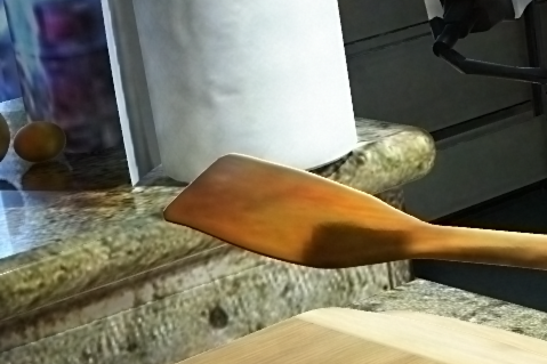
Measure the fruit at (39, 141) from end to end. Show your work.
Real size ≈ 3.8 cm
Opposite edges: (13, 141), (65, 141)
Size in pixels = 65 − 13 = 52 px
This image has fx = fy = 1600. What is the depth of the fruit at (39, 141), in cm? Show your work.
Depth = focal length × real size ÷ size in pixels = 1600 × 3.8 ÷ 52 = 116.9 cm
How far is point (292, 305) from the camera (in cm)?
111.1
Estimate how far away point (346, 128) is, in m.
1.080
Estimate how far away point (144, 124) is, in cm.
109.7
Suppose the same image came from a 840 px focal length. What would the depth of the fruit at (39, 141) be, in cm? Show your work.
Depth = focal length × real size ÷ size in pixels = 840 × 3.8 ÷ 52 = 61.4 cm
